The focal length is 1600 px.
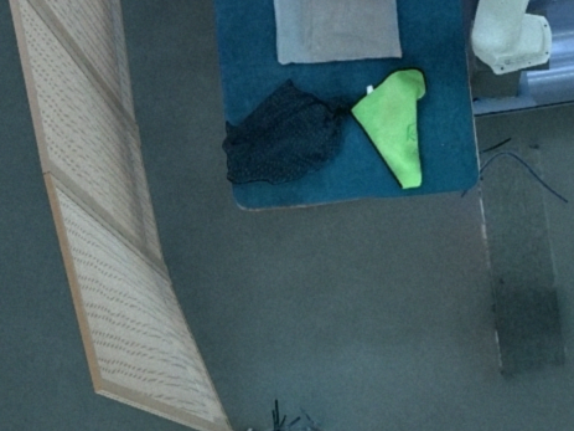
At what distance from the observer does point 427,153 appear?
4.500m

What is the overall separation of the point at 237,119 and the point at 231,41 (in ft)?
0.759

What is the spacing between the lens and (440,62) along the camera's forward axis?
4.542 metres

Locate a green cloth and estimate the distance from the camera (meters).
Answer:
(392, 121), 4.513 meters

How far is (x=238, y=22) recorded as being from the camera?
15.128 feet

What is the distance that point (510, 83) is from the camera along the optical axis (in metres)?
4.719

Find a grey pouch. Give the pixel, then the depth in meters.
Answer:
[372,22], 4.558 meters

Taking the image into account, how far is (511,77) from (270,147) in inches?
29.10

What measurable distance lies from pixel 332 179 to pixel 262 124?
0.252 meters

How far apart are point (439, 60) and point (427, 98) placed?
0.385 ft

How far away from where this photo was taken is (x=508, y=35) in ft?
13.619

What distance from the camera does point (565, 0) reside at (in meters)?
4.630

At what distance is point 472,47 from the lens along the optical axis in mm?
4527

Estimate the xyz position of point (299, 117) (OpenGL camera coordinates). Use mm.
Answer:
(35, 276, -4520)

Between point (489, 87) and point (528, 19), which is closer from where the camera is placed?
point (528, 19)

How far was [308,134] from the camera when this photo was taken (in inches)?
177.76

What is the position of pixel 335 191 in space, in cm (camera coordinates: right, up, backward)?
(13.6, 6.6, -450.3)

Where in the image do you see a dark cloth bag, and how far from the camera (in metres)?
(298, 124), 4.520 metres
